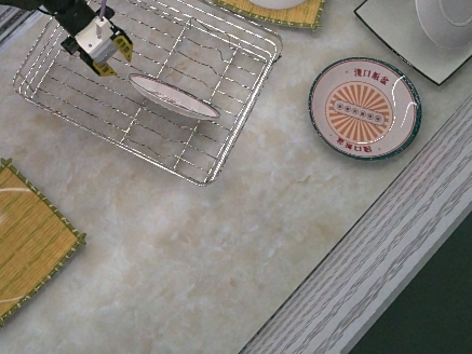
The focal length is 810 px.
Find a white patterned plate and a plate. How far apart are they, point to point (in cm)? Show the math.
White patterned plate: pixel (378, 106), depth ≈ 148.6 cm
Plate: pixel (167, 97), depth ≈ 145.3 cm
Difference in the image plane ≈ 39.0 cm
Depth difference = 148.6 - 145.3 = 3.3 cm
Distance = sqrt(difference in the image plane^2 + depth difference^2) = sqrt(39.0^2 + 3.3^2) = 39.1 cm
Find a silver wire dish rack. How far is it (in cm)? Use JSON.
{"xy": [65, 118], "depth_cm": 140.7}
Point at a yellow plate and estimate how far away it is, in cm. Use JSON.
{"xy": [16, 236], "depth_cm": 143.6}
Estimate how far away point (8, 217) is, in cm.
144.7
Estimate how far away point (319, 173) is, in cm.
146.0
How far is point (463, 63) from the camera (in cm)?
150.0
